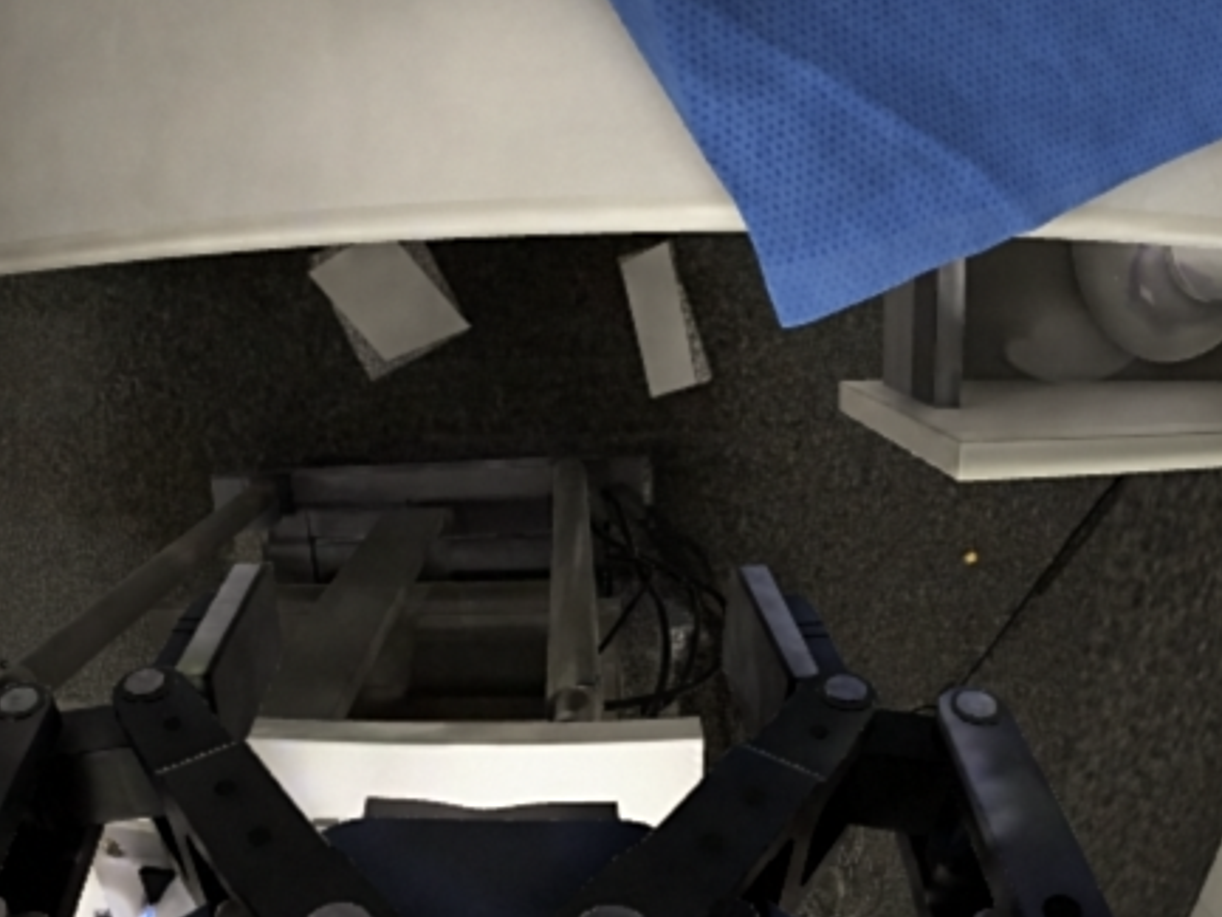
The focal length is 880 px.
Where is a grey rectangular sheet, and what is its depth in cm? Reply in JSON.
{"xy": [385, 317], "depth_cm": 120.0}
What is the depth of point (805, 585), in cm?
122.9
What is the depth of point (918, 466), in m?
1.181
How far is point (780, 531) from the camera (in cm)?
121.6
